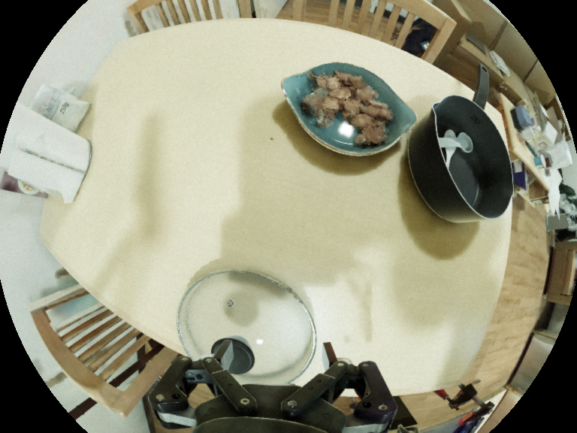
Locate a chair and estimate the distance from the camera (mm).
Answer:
[167,354], 394 mm

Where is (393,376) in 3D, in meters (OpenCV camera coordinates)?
(0.193, 0.295, 0.257)

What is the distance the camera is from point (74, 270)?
0.284 metres

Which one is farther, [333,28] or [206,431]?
[333,28]

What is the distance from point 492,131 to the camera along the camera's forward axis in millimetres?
214

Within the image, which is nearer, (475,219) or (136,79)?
(475,219)

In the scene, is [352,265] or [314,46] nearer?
[352,265]

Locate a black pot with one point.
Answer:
(490, 172)

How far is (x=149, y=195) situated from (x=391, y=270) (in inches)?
16.32

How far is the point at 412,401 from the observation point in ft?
3.003

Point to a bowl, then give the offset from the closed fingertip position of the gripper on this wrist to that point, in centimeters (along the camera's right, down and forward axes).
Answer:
(345, 142), offset (9.6, -24.0, 10.9)

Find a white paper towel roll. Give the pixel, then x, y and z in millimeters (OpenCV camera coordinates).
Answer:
(77, 151), at (-468, -144, 259)

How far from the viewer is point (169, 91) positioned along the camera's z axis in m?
0.313

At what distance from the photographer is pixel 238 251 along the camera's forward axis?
28.3 cm

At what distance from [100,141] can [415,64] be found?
756 mm

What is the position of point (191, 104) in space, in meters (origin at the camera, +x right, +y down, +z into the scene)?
(-0.180, -0.208, 0.307)

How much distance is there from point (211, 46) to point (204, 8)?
363 mm

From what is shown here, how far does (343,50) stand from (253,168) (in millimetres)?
321

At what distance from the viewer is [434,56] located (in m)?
0.372

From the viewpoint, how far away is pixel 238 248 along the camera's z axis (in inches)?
11.15

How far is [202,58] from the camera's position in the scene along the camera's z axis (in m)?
0.319
